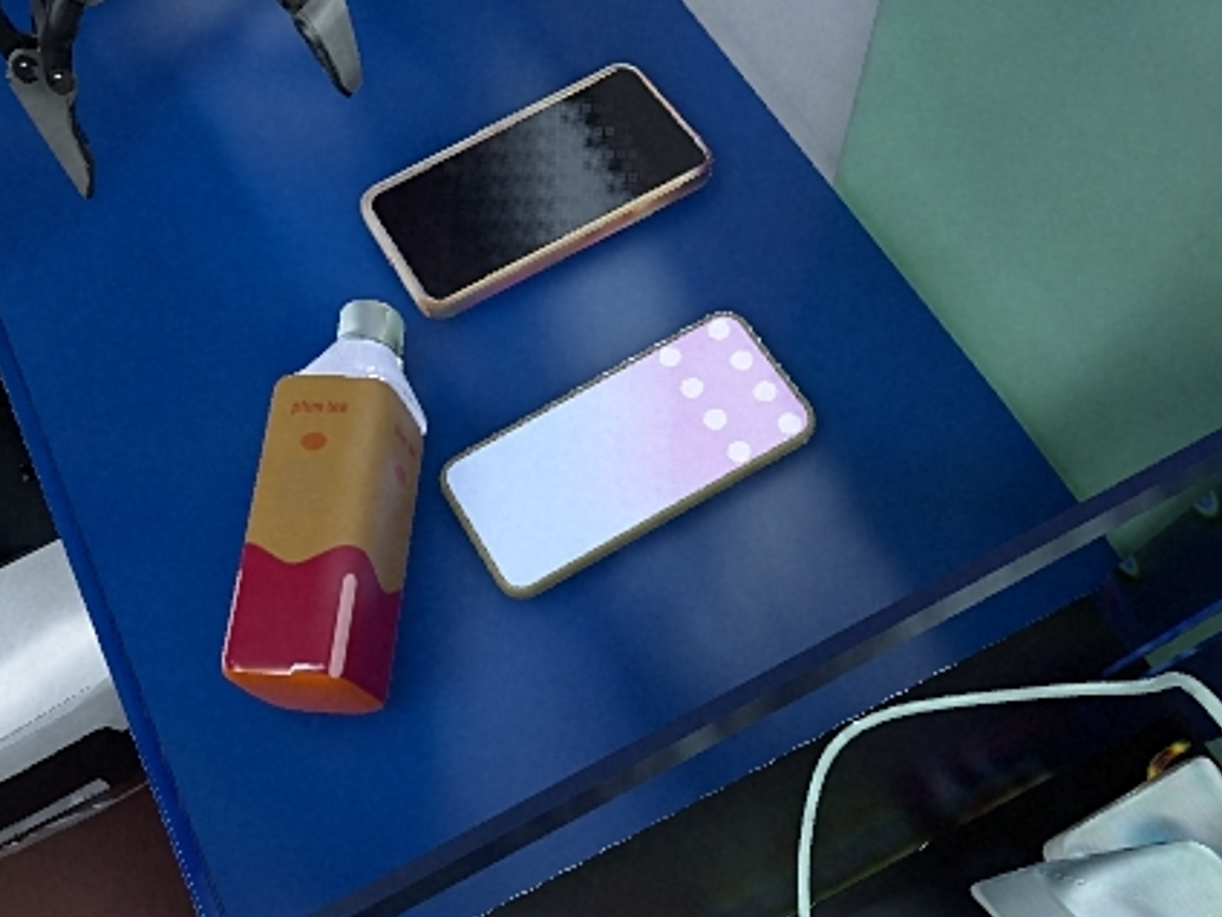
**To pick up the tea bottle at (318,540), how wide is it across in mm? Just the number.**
70

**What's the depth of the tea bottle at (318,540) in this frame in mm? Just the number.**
417

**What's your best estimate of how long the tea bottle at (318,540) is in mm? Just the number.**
161

